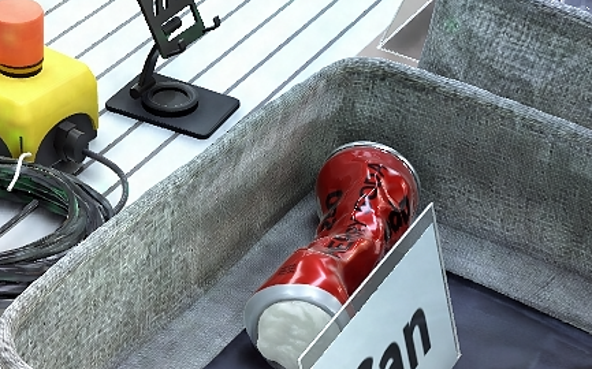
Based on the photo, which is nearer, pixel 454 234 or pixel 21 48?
pixel 454 234

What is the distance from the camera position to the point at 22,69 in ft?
3.358

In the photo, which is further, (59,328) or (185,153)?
(185,153)

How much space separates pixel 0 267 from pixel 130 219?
0.299m

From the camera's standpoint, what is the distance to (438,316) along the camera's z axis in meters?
0.670

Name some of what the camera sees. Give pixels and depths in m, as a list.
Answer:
- emergency stop button (11,105): 1.006 m
- cable coil (17,178): 0.976 m
- can sign (380,320): 0.624 m
- phone stand (164,110): 1.102 m

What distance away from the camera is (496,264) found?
2.435 ft

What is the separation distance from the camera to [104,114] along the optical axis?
1113mm

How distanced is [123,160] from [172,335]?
0.396 m

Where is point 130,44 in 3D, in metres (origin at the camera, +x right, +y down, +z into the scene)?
(-0.130, -0.110, 1.198)

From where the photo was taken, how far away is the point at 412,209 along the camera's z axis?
728mm

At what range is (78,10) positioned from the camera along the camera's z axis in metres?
1.237

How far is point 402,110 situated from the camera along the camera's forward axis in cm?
75.3

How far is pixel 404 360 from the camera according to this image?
0.644 meters

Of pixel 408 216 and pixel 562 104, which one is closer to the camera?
pixel 408 216

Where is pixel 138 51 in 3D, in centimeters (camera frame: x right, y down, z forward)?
(-12.3, -10.4, 119.0)

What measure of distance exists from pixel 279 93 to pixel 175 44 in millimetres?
109

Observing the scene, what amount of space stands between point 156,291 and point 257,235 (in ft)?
0.281
